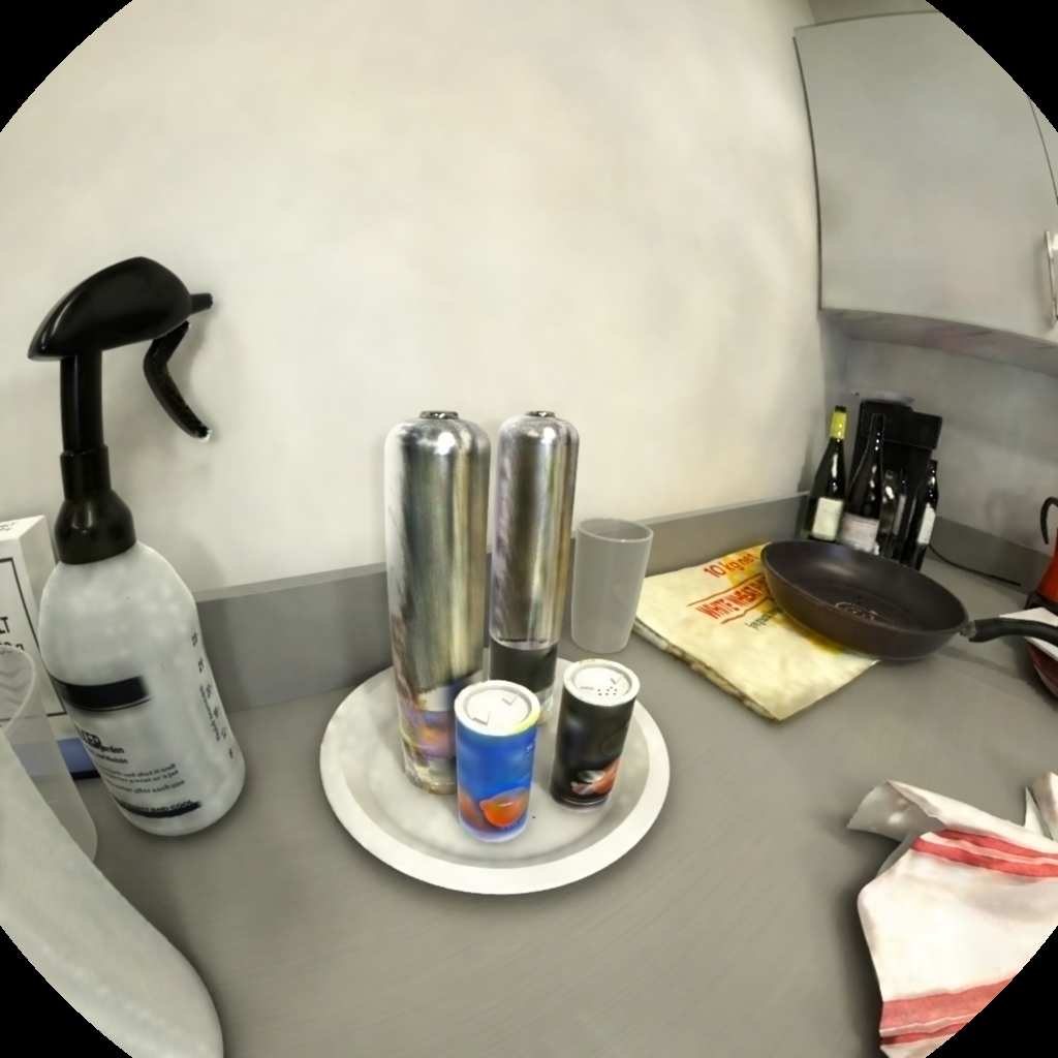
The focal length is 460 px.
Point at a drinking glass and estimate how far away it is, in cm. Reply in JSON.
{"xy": [620, 543], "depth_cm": 38.0}
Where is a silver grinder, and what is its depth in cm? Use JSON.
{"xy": [444, 454], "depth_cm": 18.4}
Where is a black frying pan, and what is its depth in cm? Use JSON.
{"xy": [928, 617], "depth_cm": 46.2}
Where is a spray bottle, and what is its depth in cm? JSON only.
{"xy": [118, 696], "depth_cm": 13.8}
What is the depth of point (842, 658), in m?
0.394
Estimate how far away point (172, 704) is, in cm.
16.3
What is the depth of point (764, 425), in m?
0.672
